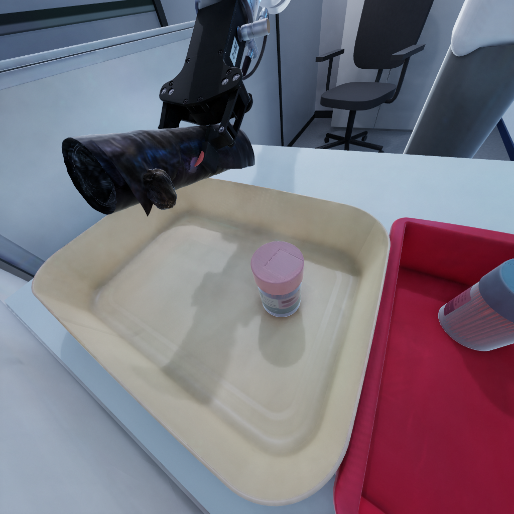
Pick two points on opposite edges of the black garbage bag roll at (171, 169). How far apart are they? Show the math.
Real size ~ 16.2 cm
Edge pixels: (71, 179), (254, 162)
Apparent size = sqrt((254 - 71)**2 + (179 - 162)**2) = 184 px
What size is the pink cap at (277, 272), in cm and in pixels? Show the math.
Real size ~ 5.3 cm
Edge pixels: (277, 241), (277, 295)
Apparent size = 295 - 241 = 54 px
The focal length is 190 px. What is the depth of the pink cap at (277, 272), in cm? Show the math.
Depth = focal length * real size / apparent size = 190 * 5.3 / 54 = 18.6 cm
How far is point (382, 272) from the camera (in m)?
0.163
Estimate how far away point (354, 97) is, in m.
1.437
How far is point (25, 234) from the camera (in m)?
0.319
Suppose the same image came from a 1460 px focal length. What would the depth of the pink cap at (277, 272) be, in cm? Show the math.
Depth = focal length * real size / apparent size = 1460 * 5.3 / 54 = 143.3 cm
